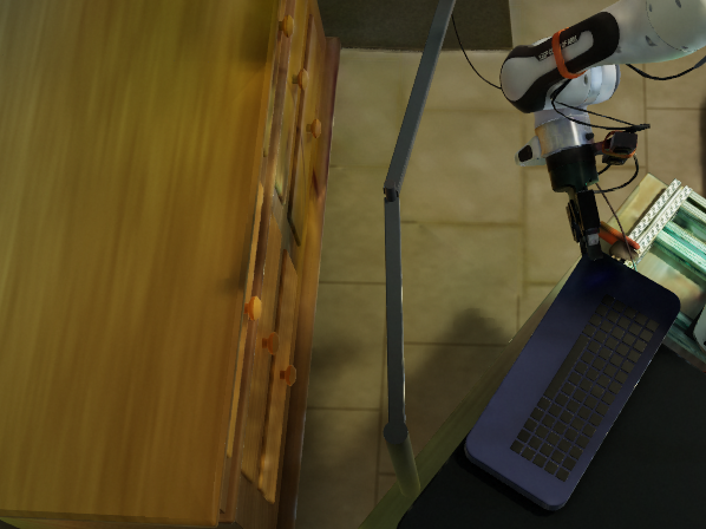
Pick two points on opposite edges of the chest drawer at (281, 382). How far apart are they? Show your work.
True span ≈ 50.0 cm
Edges: (268, 501), (294, 269)
Span in pixels = sqrt((294 - 268)^2 + (501 - 269)^2) = 233 px
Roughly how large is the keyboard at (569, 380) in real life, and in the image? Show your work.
True span ≈ 38.4 cm
Edges: (507, 485), (636, 270)
Span in pixels = sqrt((636 - 507)^2 + (485 - 270)^2) = 251 px
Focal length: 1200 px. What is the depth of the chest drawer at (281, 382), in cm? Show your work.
Depth = focal length * true span / span in pixels = 1200 * 50.0 / 233 = 257.5 cm
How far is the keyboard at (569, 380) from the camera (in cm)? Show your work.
Depth = focal length * true span / span in pixels = 1200 * 38.4 / 251 = 183.6 cm
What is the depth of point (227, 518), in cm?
204.8
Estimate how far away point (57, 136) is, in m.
2.035
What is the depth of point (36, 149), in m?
2.027
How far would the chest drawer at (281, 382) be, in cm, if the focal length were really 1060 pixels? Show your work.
Depth = focal length * true span / span in pixels = 1060 * 50.0 / 233 = 227.5 cm
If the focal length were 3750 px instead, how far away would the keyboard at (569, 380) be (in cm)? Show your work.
Depth = focal length * true span / span in pixels = 3750 * 38.4 / 251 = 573.7 cm
